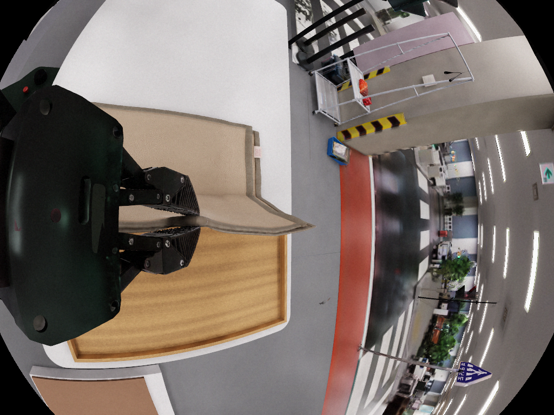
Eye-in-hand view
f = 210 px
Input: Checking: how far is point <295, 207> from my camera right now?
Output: 1.68 m.
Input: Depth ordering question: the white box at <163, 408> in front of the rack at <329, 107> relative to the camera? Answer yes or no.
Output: Yes.
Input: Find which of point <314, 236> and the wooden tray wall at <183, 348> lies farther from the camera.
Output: Point <314, 236>.
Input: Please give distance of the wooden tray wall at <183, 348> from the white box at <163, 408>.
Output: 1.18 m.
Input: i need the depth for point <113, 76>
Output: 0.26 m.
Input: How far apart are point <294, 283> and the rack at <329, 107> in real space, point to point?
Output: 1.62 m.
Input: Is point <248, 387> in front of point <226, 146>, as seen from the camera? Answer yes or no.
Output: No.
